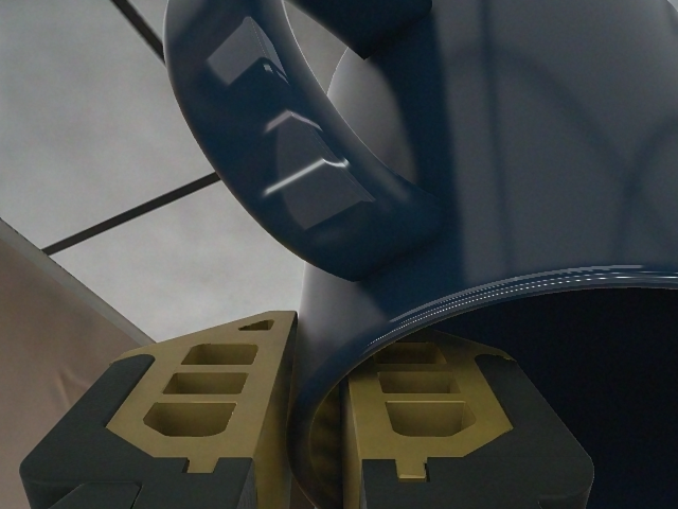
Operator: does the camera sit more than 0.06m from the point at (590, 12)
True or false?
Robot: True.
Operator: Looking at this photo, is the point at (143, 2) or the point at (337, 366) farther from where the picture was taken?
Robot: point at (143, 2)
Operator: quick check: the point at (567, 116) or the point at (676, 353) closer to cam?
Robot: point at (567, 116)
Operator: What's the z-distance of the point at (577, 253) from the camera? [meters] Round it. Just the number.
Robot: 0.09
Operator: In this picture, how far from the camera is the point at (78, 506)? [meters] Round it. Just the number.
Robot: 0.08
